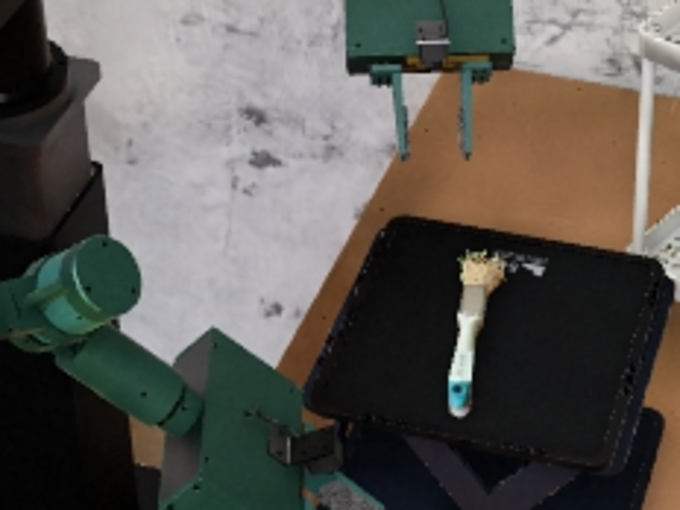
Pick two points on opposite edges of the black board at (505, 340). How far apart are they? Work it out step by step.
Actual size ≈ 25.1 cm
Edge pixels: (349, 309), (638, 368)
Size in pixels = sqrt((638 - 349)^2 + (368 - 309)^2) = 295 px
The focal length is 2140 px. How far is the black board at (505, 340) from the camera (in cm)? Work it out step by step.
Distance = focal length * actual size / size in pixels = 2140 * 25.1 / 295 = 182.1 cm
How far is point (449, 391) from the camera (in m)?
1.763
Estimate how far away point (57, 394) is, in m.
2.155
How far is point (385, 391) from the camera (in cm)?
178.0
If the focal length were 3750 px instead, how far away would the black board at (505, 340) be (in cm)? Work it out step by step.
Distance = focal length * actual size / size in pixels = 3750 * 25.1 / 295 = 319.1 cm
